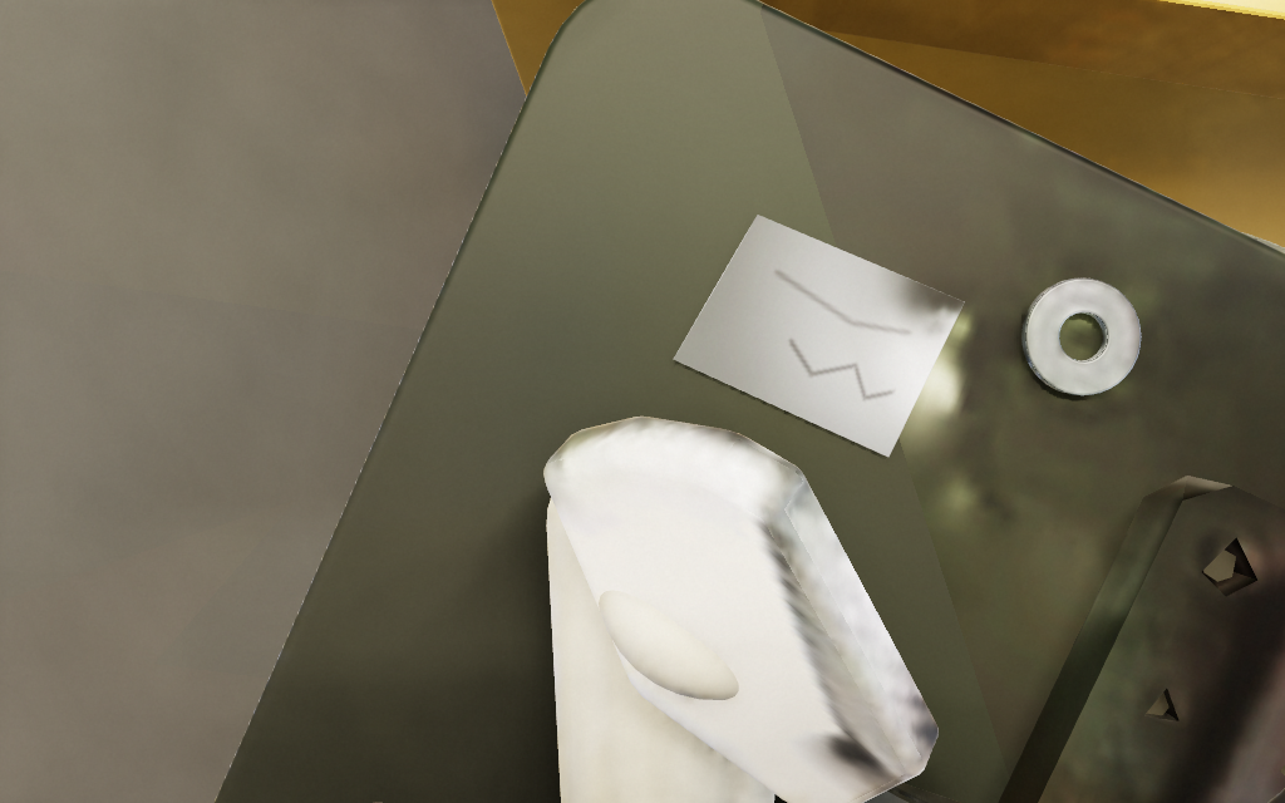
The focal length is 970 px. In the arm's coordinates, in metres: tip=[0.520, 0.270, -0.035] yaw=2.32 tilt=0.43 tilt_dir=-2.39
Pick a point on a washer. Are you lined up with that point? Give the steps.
Washer: at (1054, 305)
Going straight down, the gripper lands at: (629, 773)
Error right in the image ≈ 0.074 m
Error up in the image ≈ 0.077 m
Image right, in the arm's axes = (cos(yaw), sin(yaw)) = (cos(2.32), sin(2.32)) = (-0.681, 0.732)
Image up, in the arm's axes = (-sin(yaw), cos(yaw)) = (-0.732, -0.681)
Move = error right × image right + error up × image up = 0.074 × (-0.681, 0.732) + 0.077 × (-0.732, -0.681) = (-0.107, 0.002) m
Goal = tip + move = (0.520, 0.270) + (-0.107, 0.002) = (0.413, 0.272) m
Distance to move = √((-0.107)² + 0.002²) = 0.107 m
Lined up (within 0.02 m)? 0.107 ≥ 0.02, so no
